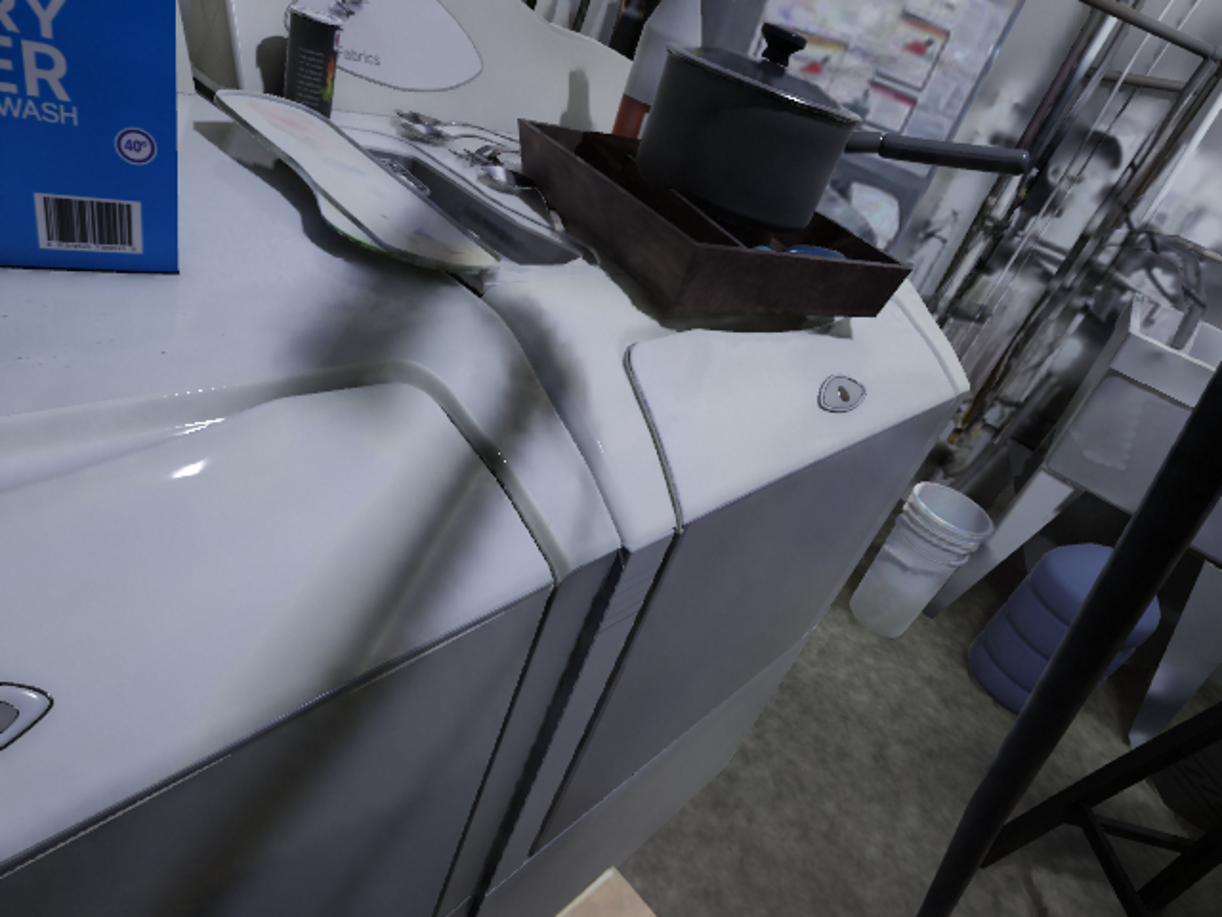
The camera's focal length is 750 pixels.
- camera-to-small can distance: 66.6 centimeters
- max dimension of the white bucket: 40.7 centimeters
